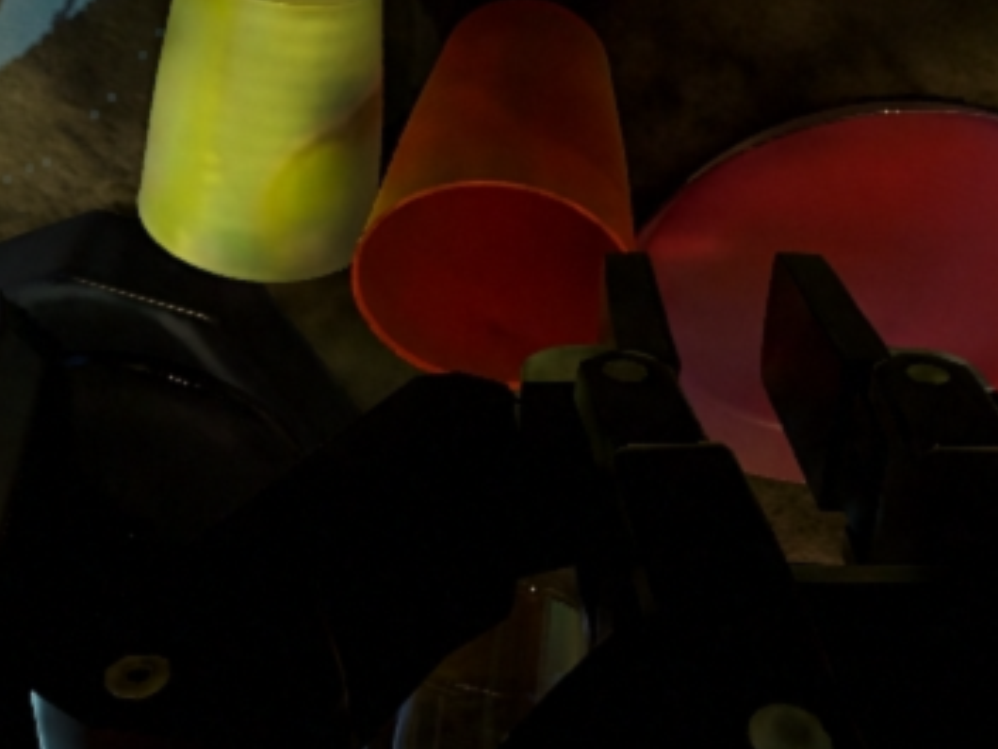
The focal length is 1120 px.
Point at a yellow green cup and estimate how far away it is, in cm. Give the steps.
Location: (253, 1)
Edges: (155, 86), (381, 118)
Span in pixels = sqrt((381 - 155)**2 + (118 - 86)**2) = 228 px
True span ~ 6.4 cm
Depth = focal length * true span / span in pixels = 1120 * 6.4 / 228 = 31.4 cm
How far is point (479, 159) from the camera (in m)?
0.272
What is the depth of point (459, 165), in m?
0.271
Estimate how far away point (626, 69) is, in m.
0.358
